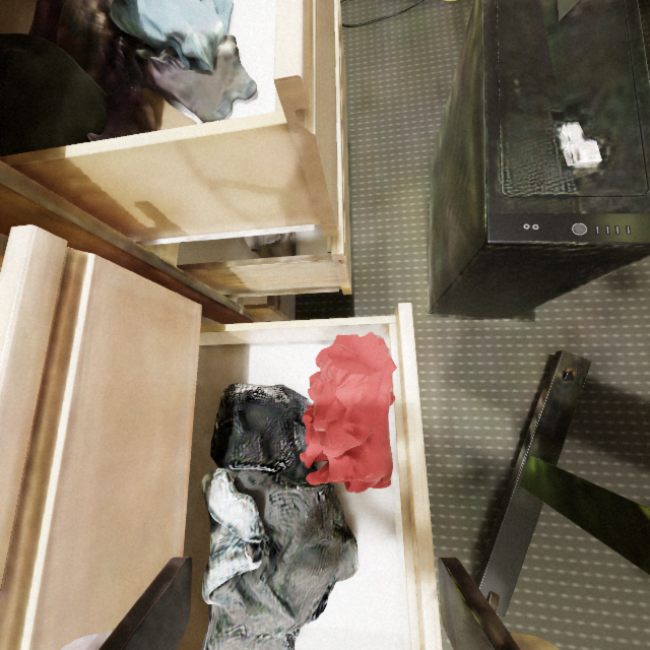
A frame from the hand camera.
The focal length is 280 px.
### Give the 3D distance separating pixel (288, 286) and the light grey clothing at (242, 550).
about 44.4 centimetres

### Give the 3D distance separating pixel (177, 132) and pixel (270, 75).
about 27.4 centimetres

### Give the 3D distance separating pixel (464, 437) and pixel (101, 145).
about 92.6 centimetres

### Give the 3D distance separating pixel (38, 170) and pixel (348, 397).
about 39.3 centimetres

### Check whether the distance from the camera to the light grey clothing at (242, 550) exceeds 30 centimetres.
yes

### Quick one: pixel (288, 286) or pixel (101, 145), which is farther out from the camera?
pixel (288, 286)

### From the camera, how far is pixel (270, 75)?
about 41.2 centimetres

### camera distance: pixel (464, 437) less than pixel (348, 397)?
no

